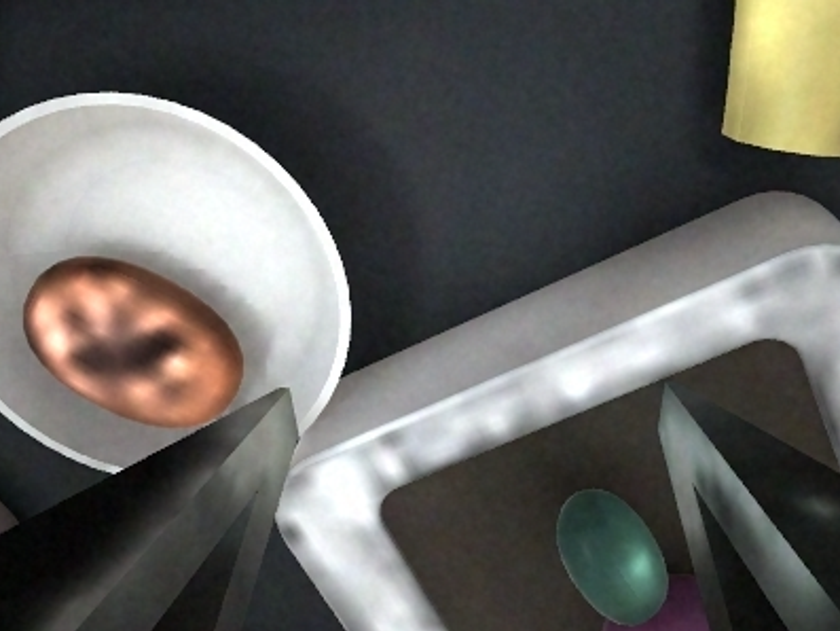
[request] How wide is the brown food from the gripper's point of view?
[reply] 3.8 cm
[request] Quick one: depth of the brown food?
[reply] 22.6 cm
[request] Give me a length estimate for the brown food.
[reply] 5.6 cm
